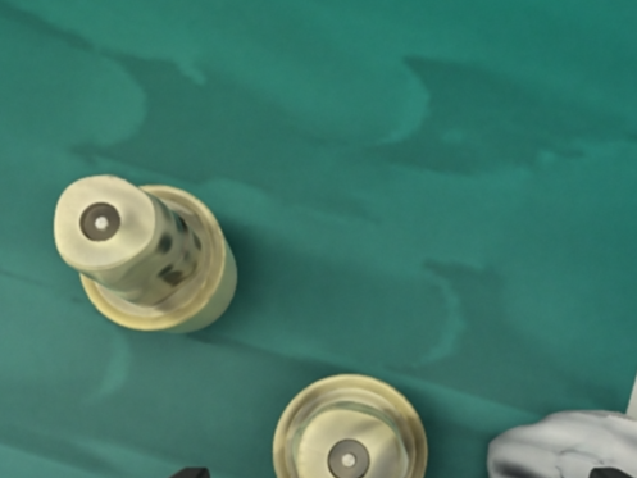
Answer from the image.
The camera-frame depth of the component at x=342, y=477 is 0.084 metres.
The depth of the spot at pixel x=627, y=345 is 0.124 metres.
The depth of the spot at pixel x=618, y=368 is 0.123 metres.
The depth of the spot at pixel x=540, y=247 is 0.129 metres.
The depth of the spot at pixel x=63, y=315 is 0.131 metres.
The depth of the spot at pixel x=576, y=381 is 0.123 metres.
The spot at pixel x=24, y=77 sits 0.141 metres from the camera.
